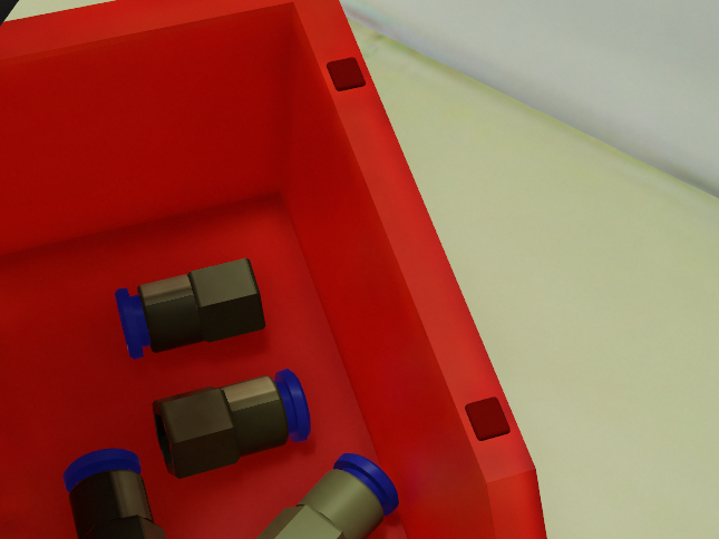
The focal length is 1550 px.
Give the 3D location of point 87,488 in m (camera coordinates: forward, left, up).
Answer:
(0.301, 0.053, -0.042)

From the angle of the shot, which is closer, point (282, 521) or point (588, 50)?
point (282, 521)

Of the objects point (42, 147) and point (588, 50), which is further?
point (588, 50)

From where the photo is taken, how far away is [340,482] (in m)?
0.306

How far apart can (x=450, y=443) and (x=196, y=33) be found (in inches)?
3.75

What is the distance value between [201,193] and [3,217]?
0.144 feet

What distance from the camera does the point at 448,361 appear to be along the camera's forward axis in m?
0.263

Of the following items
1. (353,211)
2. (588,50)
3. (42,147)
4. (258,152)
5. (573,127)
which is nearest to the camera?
(353,211)

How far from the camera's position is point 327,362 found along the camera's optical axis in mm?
335

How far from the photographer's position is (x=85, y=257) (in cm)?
34.4

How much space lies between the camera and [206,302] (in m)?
0.323

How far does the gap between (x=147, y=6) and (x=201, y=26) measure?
11 mm

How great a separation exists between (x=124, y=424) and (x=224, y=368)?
2.5 centimetres

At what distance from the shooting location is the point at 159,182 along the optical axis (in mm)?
339

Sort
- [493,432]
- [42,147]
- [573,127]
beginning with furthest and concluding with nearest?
[573,127] → [42,147] → [493,432]

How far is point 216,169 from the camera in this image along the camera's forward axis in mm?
342

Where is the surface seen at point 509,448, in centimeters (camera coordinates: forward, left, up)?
(25.5, -2.5, -3.0)

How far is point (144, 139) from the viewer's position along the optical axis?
324mm

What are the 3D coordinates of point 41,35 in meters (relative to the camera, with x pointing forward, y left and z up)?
(0.292, 0.060, 0.044)

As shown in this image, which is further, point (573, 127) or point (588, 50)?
point (573, 127)

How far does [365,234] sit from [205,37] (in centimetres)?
5.1

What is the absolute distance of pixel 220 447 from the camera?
0.310 metres

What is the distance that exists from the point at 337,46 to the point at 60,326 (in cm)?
9.0
